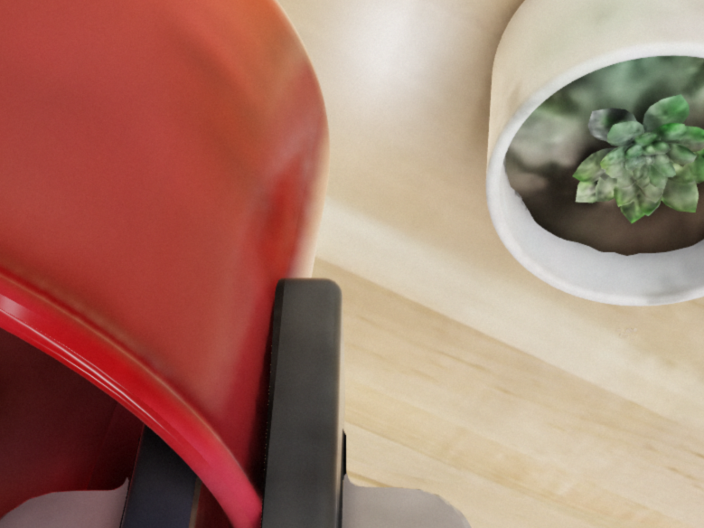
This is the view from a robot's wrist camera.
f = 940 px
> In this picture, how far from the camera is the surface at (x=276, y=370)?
That's 0.094 meters.
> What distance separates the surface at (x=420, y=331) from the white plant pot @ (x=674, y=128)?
Roughly 0.149 meters in a straight line.
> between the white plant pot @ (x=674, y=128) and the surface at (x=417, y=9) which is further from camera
The farther one is the surface at (x=417, y=9).
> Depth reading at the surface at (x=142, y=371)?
About 0.072 meters.
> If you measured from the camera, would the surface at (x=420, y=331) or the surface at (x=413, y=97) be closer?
The surface at (x=413, y=97).
